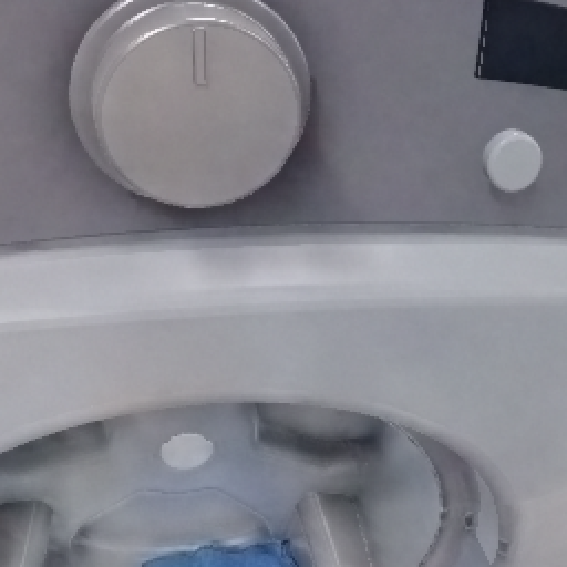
1. How much distance separates the camera from the washing machine dial at pixel (145, 83)? No need to be exact.
12cm
2. How far is the surface at (539, 118) away from the washing machine dial at pixel (145, 83)? No need to be exact.
10cm
3. Which is the more faraway one, the surface at (27, 211) or the surface at (384, 331)?
the surface at (384, 331)
4. Give me the depth of the surface at (96, 202). No need to be exact.
15cm
5. i need the depth for the surface at (539, 118)
No need to be exact.
16cm
6. In three-dimensional space, how far apart are the surface at (96, 202) and the surface at (342, 189)? No need to be exact.
6cm
7. Let me know the depth of the surface at (390, 89). No need to be exact.
15cm
8. Work out how far the surface at (342, 189) is from the camera's viewpoint. No need to be exact.
16cm
